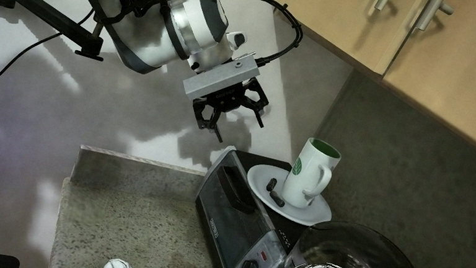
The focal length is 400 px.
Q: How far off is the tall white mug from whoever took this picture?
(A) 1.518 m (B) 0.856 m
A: (B) 0.856 m
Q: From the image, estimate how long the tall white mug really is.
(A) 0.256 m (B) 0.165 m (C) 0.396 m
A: (B) 0.165 m
